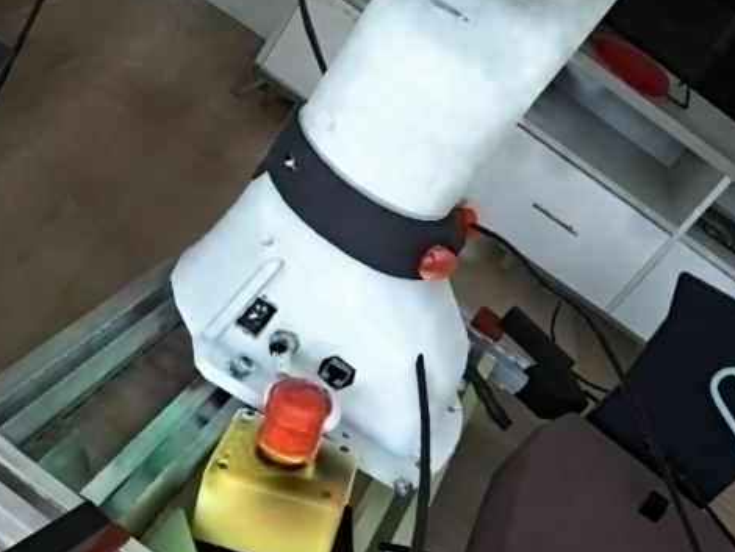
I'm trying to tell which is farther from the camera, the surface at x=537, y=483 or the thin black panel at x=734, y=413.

The thin black panel at x=734, y=413

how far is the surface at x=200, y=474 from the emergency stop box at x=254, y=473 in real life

8.1 centimeters

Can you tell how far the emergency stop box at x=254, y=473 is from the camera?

58.6 centimeters

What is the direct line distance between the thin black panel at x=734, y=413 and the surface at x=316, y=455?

40.4 centimeters

